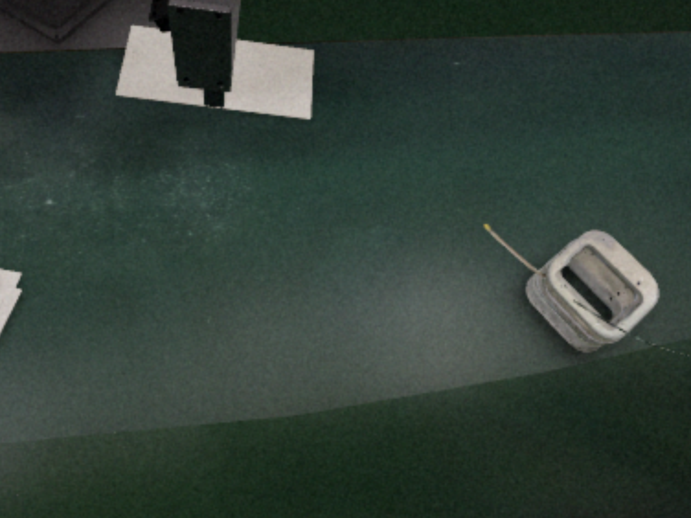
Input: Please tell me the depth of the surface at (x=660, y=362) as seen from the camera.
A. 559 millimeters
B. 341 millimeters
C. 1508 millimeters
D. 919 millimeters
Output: A. 559 millimeters
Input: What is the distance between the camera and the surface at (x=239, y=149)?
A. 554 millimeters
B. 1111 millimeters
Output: A. 554 millimeters
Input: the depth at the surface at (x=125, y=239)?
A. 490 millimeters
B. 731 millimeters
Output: A. 490 millimeters
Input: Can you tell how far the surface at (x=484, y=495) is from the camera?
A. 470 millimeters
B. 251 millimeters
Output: A. 470 millimeters
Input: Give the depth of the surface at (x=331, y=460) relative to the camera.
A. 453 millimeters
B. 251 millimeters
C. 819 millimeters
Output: A. 453 millimeters
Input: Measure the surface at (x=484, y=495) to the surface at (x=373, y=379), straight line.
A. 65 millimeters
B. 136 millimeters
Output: B. 136 millimeters
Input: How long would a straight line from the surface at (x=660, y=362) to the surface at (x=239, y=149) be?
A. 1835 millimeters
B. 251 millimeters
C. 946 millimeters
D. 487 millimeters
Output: D. 487 millimeters
